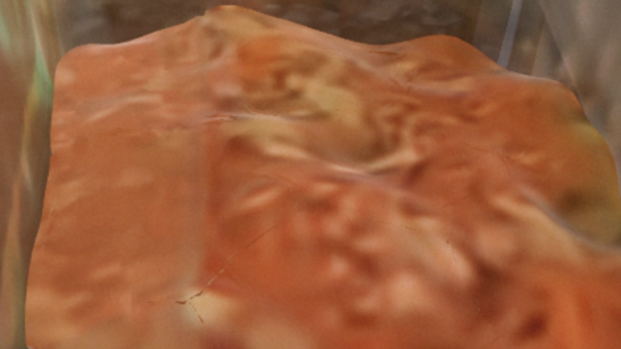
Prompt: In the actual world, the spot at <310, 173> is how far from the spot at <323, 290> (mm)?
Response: 25

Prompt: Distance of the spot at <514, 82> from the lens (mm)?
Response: 195

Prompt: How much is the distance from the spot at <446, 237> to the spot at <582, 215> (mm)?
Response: 35

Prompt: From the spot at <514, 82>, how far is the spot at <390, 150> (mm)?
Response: 40

